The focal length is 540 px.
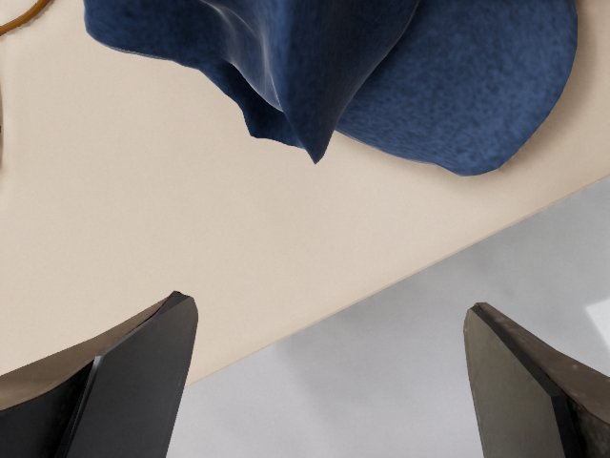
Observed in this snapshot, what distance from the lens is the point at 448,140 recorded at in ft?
0.80

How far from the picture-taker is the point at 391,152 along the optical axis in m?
0.27

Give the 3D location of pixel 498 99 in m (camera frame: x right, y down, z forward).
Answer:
(0.081, -0.054, 0.228)

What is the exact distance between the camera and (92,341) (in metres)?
0.11

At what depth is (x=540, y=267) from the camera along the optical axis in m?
0.96

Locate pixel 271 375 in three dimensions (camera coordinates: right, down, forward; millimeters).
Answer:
(-86, 370, 1373)

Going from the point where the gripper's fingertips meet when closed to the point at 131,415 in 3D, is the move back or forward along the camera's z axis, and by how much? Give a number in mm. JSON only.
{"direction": "back", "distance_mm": 34}

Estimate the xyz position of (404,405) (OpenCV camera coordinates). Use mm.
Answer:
(216, 383, 1176)

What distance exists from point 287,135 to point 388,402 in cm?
105.2

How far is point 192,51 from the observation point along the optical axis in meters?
0.23

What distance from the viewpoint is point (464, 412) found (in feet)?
3.61

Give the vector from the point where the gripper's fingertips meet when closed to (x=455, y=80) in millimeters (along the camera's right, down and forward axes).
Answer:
(59, -81, 90)

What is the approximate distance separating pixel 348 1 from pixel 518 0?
0.257 feet

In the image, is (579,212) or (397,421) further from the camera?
(397,421)

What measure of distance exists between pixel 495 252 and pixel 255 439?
2.755 ft

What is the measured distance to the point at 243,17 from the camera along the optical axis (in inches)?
7.34

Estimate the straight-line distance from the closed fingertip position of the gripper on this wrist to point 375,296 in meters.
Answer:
1.03

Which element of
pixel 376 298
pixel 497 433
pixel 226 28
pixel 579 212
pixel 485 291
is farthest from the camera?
pixel 376 298

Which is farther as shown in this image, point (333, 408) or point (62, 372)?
point (333, 408)

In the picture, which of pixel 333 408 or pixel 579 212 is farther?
pixel 333 408

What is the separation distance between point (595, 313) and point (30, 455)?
1.01 m

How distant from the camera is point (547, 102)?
8.67 inches

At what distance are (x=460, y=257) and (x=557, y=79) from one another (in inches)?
33.53

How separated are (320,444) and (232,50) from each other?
1267 millimetres

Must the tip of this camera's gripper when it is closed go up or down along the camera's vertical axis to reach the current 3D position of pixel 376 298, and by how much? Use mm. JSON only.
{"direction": "down", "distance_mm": 130}

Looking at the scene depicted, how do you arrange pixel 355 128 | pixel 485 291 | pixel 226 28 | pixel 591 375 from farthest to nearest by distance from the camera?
1. pixel 485 291
2. pixel 355 128
3. pixel 226 28
4. pixel 591 375

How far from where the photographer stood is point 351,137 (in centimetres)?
28.6
